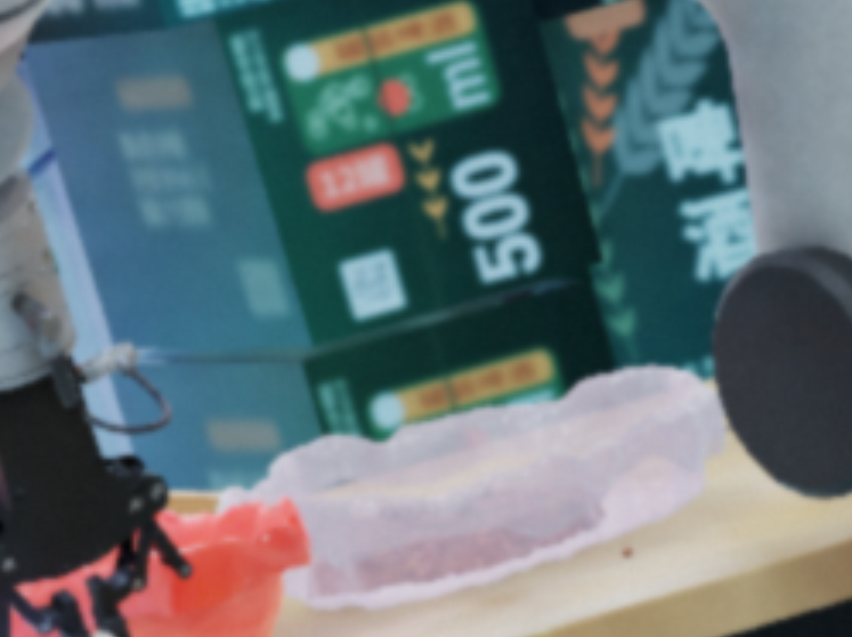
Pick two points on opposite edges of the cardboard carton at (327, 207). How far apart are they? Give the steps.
Physical span ≈ 20.0 cm
Opposite edges: (271, 3), (361, 331)
Span in pixels = √((361 − 271)² + (331 − 3)²) = 340 px
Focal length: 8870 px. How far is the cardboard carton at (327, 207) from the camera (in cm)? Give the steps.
Distance = focal length × physical span / span in pixels = 8870 × 20.0 / 340 = 521.8 cm
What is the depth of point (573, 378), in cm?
527.6
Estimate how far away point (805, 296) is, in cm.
358.7
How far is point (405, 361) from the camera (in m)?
5.232
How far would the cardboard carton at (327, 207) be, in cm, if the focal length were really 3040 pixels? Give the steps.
Distance = focal length × physical span / span in pixels = 3040 × 20.0 / 340 = 178.8 cm
